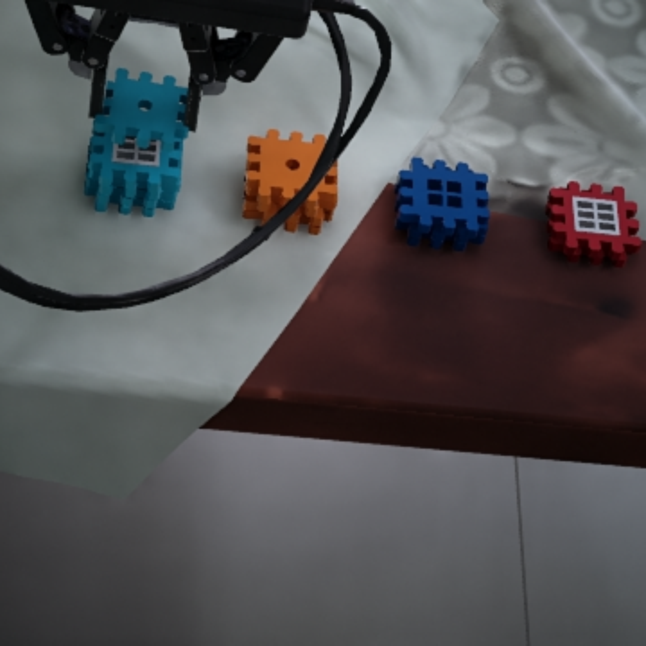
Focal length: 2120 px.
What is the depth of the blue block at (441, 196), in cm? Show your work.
Physical size ≈ 4.9 cm
Edges: (398, 192), (487, 202)
Size in the image = √((487 - 398)² + (202 - 192)²) = 90 px
Distance from the camera = focal length · physical size / size in the image = 2120 · 4.9 / 90 = 115.4 cm
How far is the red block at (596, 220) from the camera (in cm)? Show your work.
Physical size ≈ 4.8 cm
Edges: (549, 216), (638, 224)
Size in the image = √((638 - 549)² + (224 - 216)²) = 89 px
Distance from the camera = focal length · physical size / size in the image = 2120 · 4.8 / 89 = 114.3 cm
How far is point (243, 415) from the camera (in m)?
1.064
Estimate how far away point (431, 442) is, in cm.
108.1
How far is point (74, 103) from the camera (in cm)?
115.5
